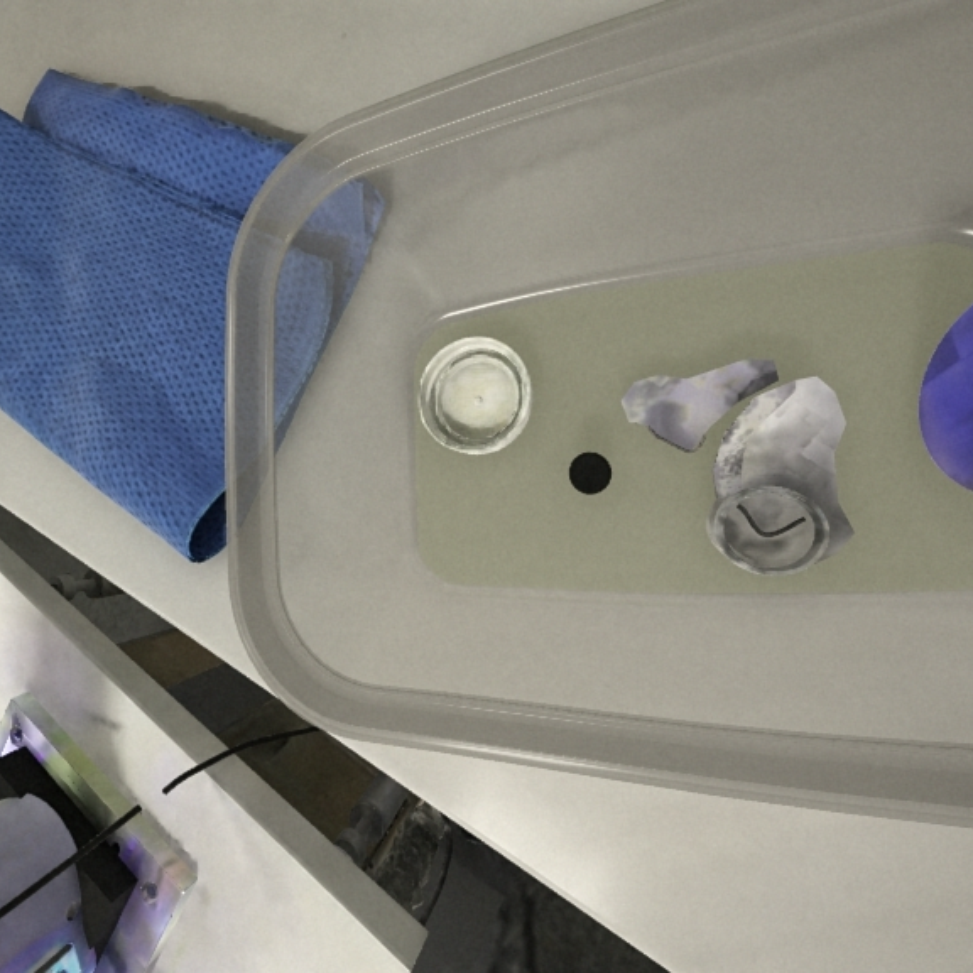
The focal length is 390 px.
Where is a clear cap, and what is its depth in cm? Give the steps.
Location: (477, 391)
Opposite edges: (474, 336), (474, 454)
Size in the image = 454 − 336 = 118 px
True size ≈ 3.2 cm
Depth = focal length × true size / size in the image = 390 × 3.2 / 118 = 10.6 cm
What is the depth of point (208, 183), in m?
0.142
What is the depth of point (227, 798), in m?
0.313
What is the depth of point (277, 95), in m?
0.143
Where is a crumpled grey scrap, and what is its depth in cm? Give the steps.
Location: (757, 463)
Opposite edges: (769, 390), (783, 575)
Size in the image = √((783 − 769)² + (575 − 390)²) = 186 px
True size ≈ 4.0 cm
Depth = focal length × true size / size in the image = 390 × 4.0 / 186 = 8.4 cm
